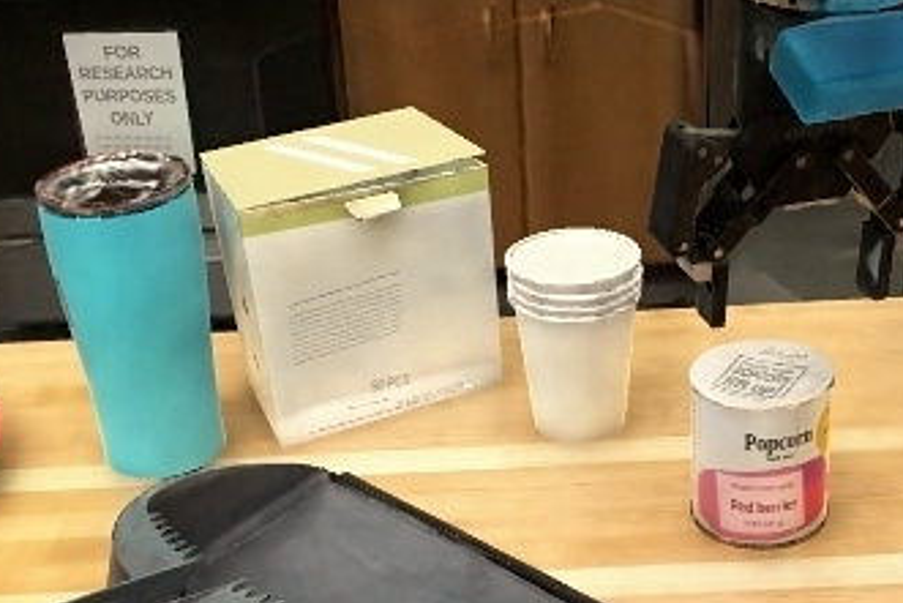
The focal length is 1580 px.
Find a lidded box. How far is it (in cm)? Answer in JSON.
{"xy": [394, 227], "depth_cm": 93.6}
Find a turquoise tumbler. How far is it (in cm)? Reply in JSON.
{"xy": [151, 413], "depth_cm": 92.1}
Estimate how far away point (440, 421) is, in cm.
98.6
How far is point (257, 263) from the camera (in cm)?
90.6
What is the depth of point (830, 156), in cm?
75.7
